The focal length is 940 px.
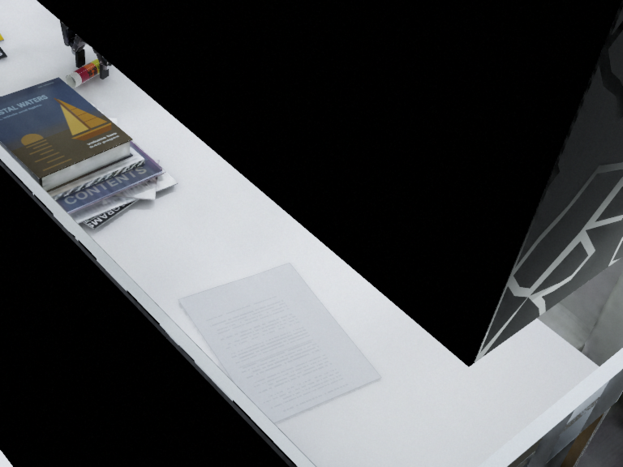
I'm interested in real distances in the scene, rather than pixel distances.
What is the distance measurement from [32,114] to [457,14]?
1.157 metres

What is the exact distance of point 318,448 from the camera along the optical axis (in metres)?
1.368

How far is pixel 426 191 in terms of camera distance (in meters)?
0.838

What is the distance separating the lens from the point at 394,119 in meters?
0.833

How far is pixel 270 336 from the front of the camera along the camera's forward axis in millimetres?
1510

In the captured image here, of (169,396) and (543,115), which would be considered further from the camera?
(169,396)

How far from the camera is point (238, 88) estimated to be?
98.9 centimetres

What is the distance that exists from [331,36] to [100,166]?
0.920m

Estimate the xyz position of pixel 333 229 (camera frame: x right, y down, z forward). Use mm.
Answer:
(23, -5, 958)

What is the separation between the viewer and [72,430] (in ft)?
5.939

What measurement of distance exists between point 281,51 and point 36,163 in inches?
32.67

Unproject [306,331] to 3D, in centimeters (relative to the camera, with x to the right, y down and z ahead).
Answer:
(-0.9, 15.9, 153.1)

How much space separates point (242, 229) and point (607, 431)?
1410 millimetres

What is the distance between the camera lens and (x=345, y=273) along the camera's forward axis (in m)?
1.648

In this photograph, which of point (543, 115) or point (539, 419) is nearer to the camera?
point (543, 115)

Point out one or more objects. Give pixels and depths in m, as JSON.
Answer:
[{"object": "paper", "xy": [302, 362], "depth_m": 1.482}, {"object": "thin book", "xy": [78, 186], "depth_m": 1.644}, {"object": "blue magazine", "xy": [110, 189], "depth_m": 1.664}]

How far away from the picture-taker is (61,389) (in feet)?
5.802

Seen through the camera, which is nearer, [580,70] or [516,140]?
[580,70]
